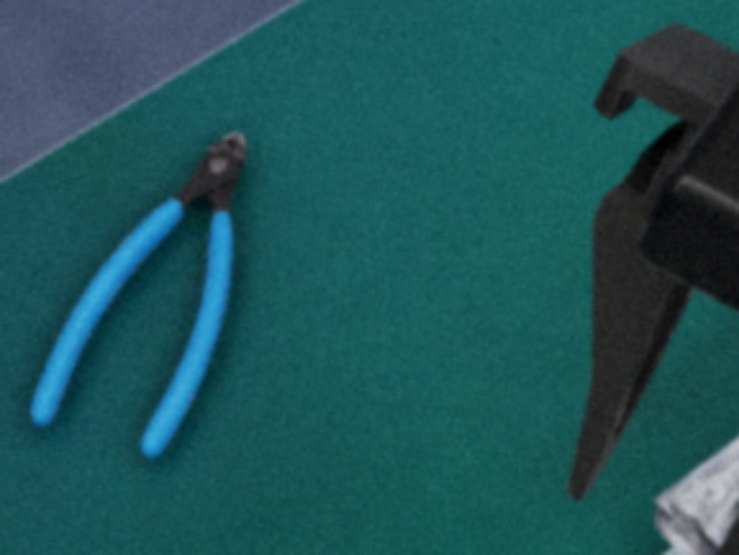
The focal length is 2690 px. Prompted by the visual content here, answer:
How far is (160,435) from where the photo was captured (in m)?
0.801

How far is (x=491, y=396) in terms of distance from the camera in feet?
2.660

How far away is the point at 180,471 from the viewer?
80.3cm

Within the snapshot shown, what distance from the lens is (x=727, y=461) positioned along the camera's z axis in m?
0.738

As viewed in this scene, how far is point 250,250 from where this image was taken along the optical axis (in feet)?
2.783

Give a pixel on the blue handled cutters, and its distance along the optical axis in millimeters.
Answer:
(227, 165), 859 millimeters

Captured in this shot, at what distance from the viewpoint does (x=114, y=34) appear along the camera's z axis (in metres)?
1.892

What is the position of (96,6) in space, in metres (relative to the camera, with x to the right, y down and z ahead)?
(-0.195, -0.193, 1.909)

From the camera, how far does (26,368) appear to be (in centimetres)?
82.9

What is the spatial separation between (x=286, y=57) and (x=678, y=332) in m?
0.167

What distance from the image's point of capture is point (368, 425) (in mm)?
808

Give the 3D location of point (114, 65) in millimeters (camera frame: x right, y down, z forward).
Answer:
(-179, -148, 1876)

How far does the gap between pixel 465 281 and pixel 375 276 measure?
0.028m

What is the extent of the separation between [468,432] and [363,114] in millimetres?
127

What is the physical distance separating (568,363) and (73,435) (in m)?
0.151
